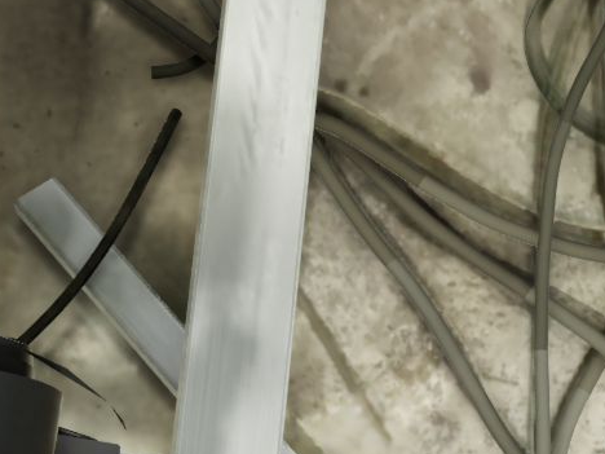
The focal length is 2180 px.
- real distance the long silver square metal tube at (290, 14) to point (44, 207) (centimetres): 15.8
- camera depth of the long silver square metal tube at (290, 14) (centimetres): 107.2
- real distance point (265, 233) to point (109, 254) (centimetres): 9.9
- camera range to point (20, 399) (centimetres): 69.0
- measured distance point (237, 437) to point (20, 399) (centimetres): 32.4
